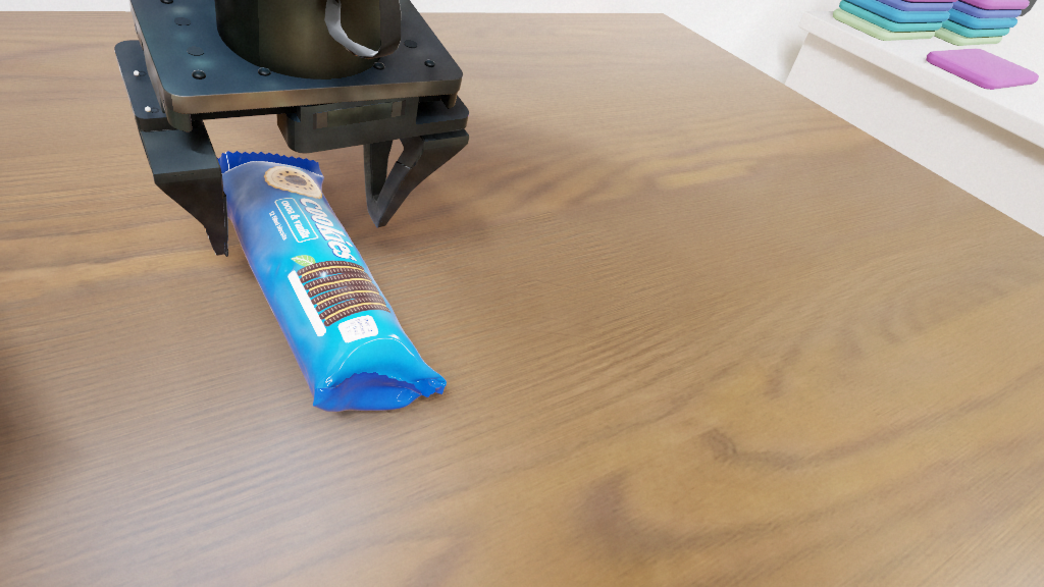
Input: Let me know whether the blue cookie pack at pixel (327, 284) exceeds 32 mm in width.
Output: yes
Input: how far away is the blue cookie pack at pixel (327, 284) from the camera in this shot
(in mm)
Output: about 270 mm
